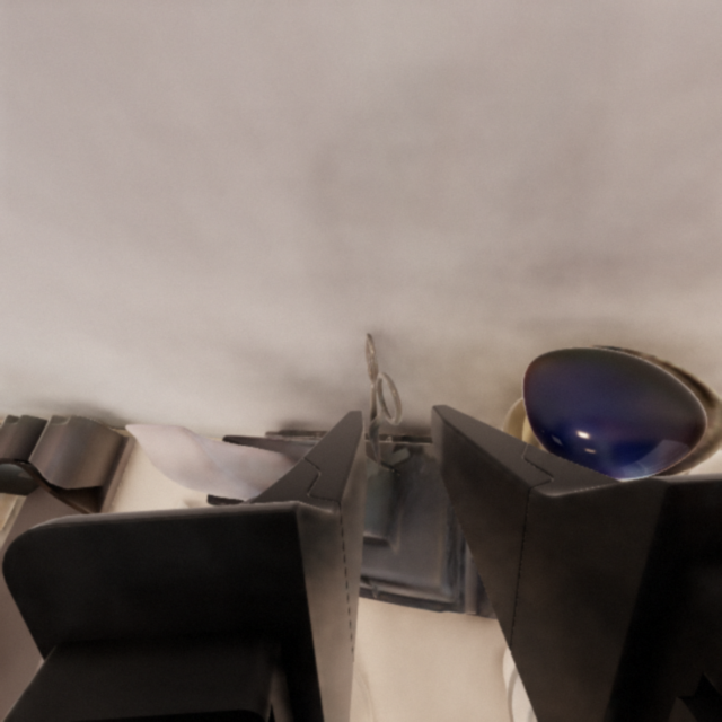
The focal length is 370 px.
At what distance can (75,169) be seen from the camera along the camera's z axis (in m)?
0.095

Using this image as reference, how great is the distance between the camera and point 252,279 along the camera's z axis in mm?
125

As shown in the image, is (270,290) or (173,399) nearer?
(270,290)

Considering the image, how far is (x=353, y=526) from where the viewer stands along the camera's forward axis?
0.072m

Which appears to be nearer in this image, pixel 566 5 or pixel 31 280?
pixel 566 5

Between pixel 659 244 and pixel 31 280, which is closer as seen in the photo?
pixel 659 244

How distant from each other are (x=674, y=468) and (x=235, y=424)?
0.285 meters

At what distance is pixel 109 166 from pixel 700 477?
0.415 feet

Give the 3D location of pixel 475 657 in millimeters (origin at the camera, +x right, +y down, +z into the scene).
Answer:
(66, 171, 214)

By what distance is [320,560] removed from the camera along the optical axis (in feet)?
0.145

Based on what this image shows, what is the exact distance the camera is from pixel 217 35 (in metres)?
0.064

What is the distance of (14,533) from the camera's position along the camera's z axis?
0.338 metres

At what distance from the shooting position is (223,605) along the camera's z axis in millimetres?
38

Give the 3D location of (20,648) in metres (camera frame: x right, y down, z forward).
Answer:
(-0.262, 0.221, 0.284)

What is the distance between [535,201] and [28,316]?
225 mm

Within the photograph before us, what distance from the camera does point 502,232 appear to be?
9.2 cm

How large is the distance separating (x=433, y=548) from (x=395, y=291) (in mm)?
148
